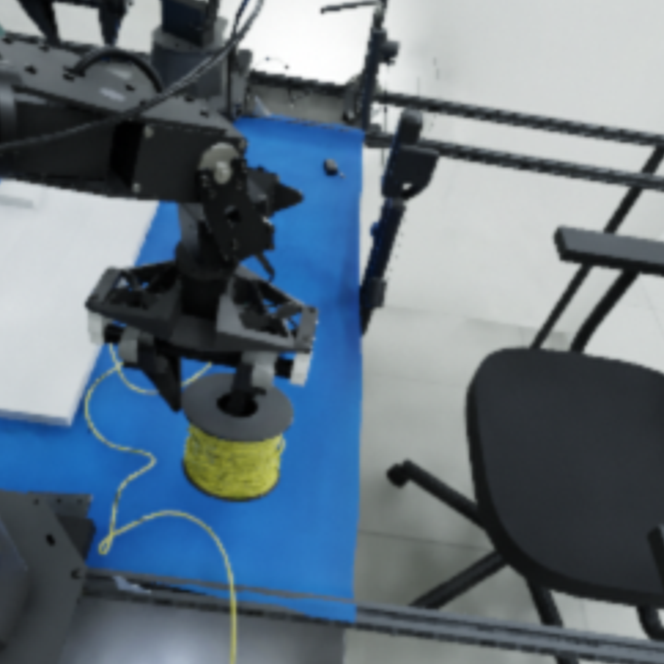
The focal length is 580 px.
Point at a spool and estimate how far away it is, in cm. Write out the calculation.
Location: (256, 434)
Edge pixels: (187, 437), (281, 437)
Span in the image = 281 − 187 = 94 px
Real span ≈ 7.8 cm
Distance from the camera = focal length × real span / span in the image = 580 × 7.8 / 94 = 48.1 cm
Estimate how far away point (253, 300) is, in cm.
39.3
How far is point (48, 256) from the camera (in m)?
0.748
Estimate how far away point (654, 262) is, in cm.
99.2
